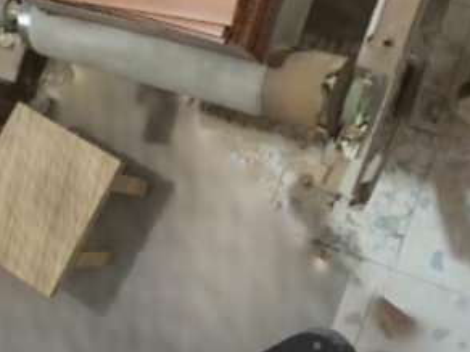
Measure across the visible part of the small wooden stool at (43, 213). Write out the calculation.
Physical span ≈ 33.4 cm
Edges: (10, 271), (87, 139)
Span in the image = √((87 - 10)² + (271 - 139)²) = 153 px
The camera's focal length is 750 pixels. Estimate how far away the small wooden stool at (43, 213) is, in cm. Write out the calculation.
Distance from the camera = focal length × physical span / span in the image = 750 × 33.4 / 153 = 163.7 cm
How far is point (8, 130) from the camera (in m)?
1.643
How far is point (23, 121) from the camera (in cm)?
163.1
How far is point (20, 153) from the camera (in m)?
1.630
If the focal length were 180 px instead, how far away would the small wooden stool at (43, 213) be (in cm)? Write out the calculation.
Distance from the camera = focal length × physical span / span in the image = 180 × 33.4 / 153 = 39.3 cm
